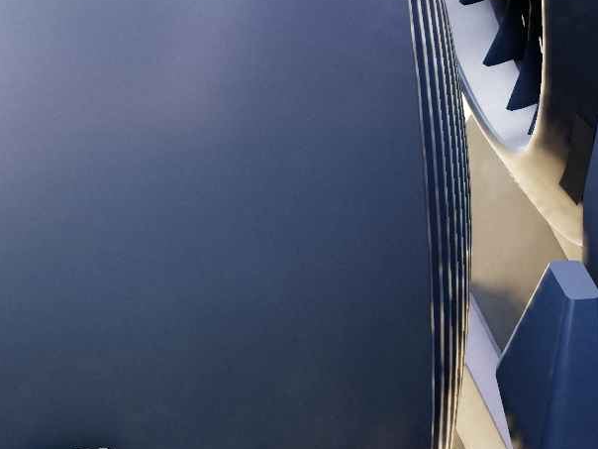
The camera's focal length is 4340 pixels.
The surface at (498, 57) and the surface at (571, 81) sit about 8.9 centimeters from each other.
The surface at (336, 367) and the surface at (562, 368) sit about 3.1 centimeters from each other.
The surface at (162, 251) and the surface at (307, 282) sit about 2.1 centimeters from each other.
The surface at (336, 367) sits 58.8 centimeters from the camera.
Measured from the camera, the surface at (571, 81) sits behind the surface at (307, 282) by 14.0 centimeters.
The front-to-back separation from the surface at (162, 251) back to the surface at (498, 57) is 23.6 centimeters.
By my estimate, the surface at (562, 368) is 58.7 centimeters from the camera.
The z-distance from the camera to the surface at (107, 273) is 57.2 centimeters.
